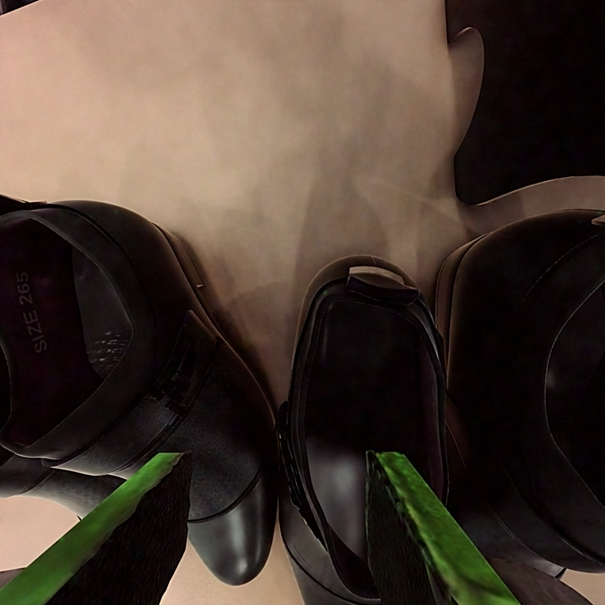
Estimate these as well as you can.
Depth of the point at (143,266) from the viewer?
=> That's 123 millimetres.
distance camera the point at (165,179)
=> 190 millimetres, roughly.
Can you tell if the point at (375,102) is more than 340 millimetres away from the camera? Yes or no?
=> No
